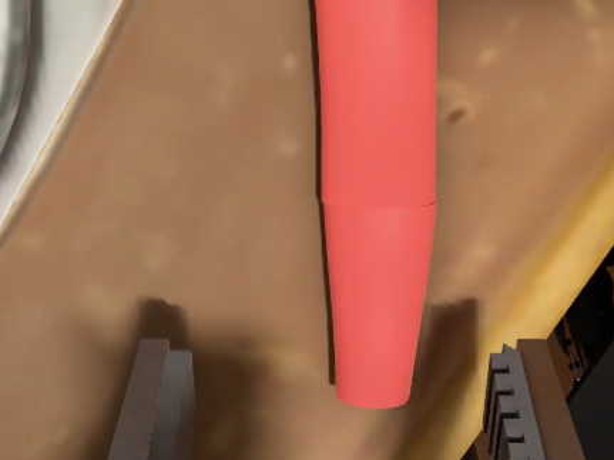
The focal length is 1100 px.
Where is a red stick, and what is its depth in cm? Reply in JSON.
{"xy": [379, 94], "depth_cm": 14.9}
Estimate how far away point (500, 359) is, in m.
0.139
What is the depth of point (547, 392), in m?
0.133
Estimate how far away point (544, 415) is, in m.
0.130
